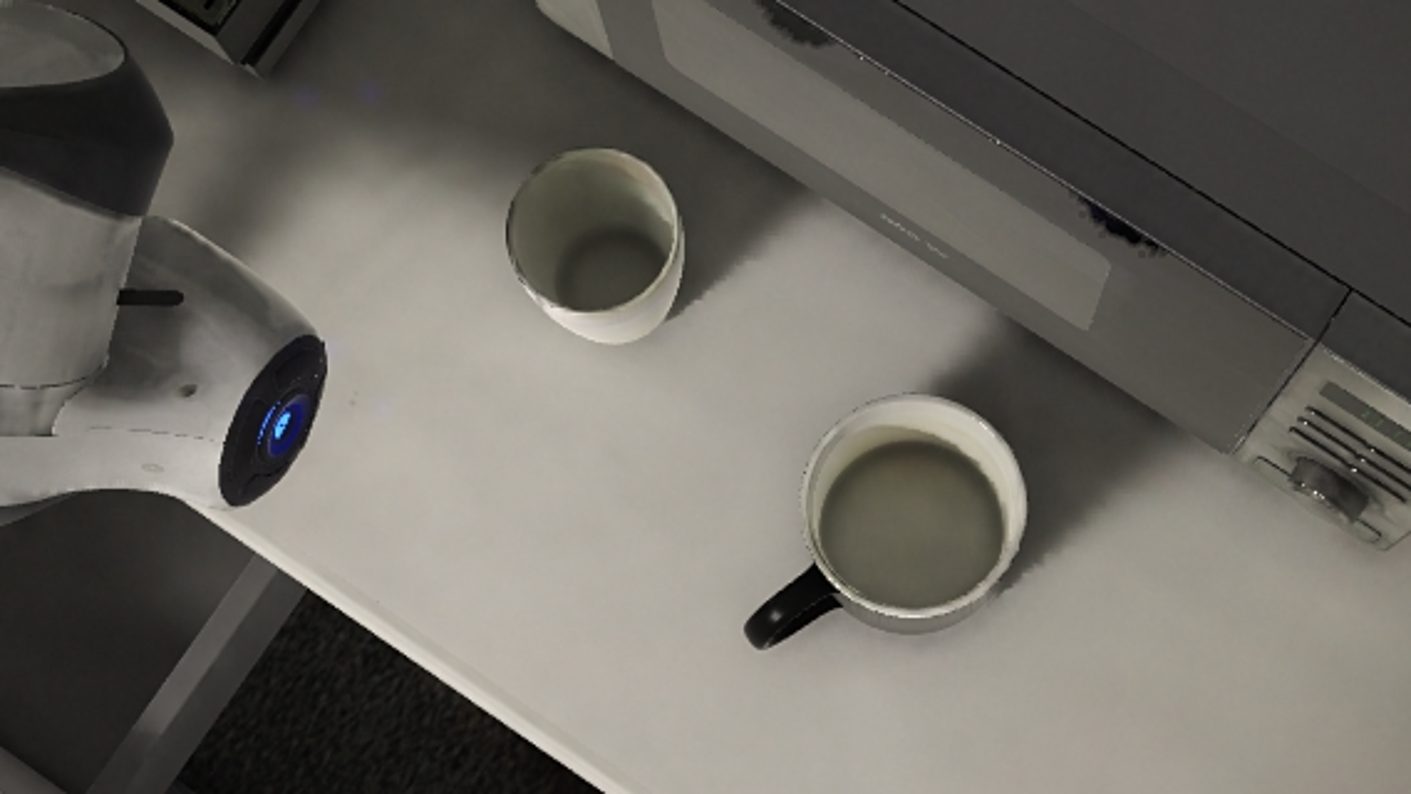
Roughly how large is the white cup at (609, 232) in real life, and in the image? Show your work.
True span ~ 7.2 cm
Endpoints: (538, 304), (664, 178)
Apparent span = sqrt((664 - 538)**2 + (304 - 178)**2) = 178 px
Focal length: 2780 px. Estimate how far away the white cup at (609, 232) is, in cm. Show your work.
Distance from the camera = focal length * true span / apparent span = 2780 * 7.2 / 178 = 112.4 cm
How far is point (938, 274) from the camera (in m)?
1.222
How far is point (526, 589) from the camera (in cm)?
120.9
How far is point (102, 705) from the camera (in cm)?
140.9
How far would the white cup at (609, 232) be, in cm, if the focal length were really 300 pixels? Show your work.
Distance from the camera = focal length * true span / apparent span = 300 * 7.2 / 178 = 12.1 cm
